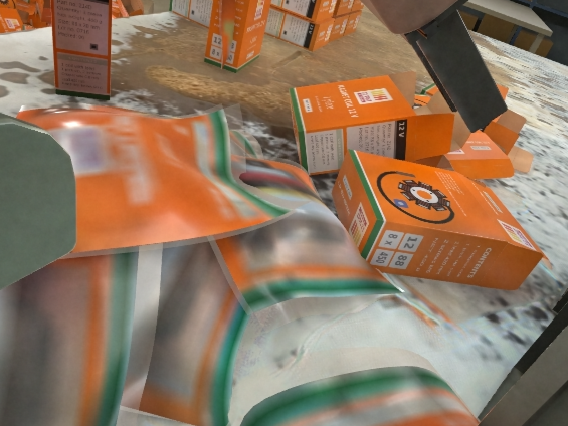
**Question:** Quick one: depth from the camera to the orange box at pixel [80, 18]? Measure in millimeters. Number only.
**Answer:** 397

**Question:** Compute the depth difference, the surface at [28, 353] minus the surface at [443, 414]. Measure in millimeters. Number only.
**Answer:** -30

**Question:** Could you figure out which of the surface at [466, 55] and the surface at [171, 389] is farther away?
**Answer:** surface at [466, 55]

